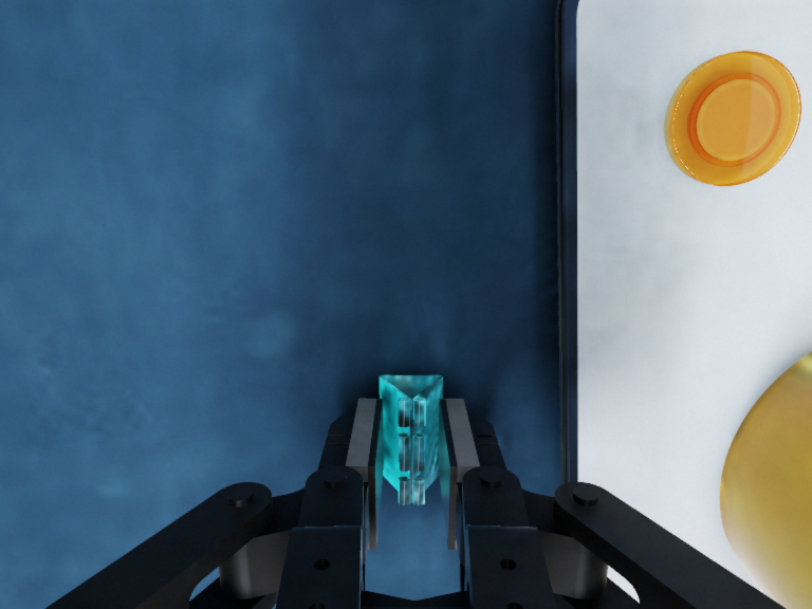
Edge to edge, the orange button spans 1.2 inches.
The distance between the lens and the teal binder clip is 6.1 inches.
